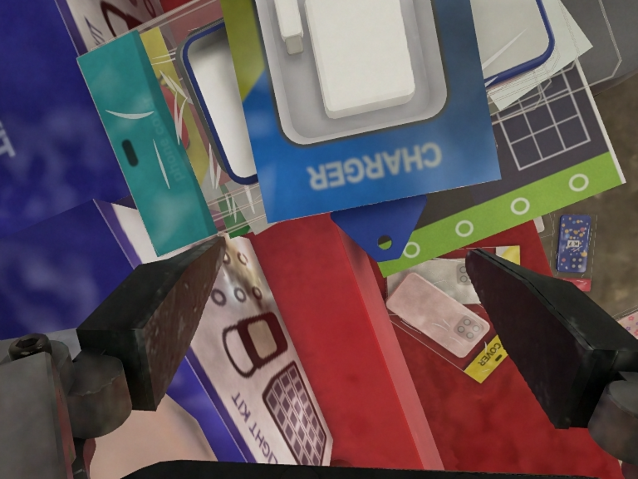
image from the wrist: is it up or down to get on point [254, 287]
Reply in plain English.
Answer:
In this camera frame, the fingers aim at point [254, 287] once they move down.
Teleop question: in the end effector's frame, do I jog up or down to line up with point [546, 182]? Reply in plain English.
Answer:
In gripper coordinates, the vertical direction toward point [546, 182] is down.
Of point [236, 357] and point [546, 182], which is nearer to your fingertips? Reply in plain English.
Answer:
If you compare point [236, 357] and point [546, 182], the one nearest the gripper jaws is point [236, 357].
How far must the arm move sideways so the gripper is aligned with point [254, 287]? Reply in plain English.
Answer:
The side offset from the fingertips to point [254, 287] works out to 7.7 cm left.
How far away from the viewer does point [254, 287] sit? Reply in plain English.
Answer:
Seen from the camera, point [254, 287] lies at a depth of 38.0 cm.
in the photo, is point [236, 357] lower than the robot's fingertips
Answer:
Yes.
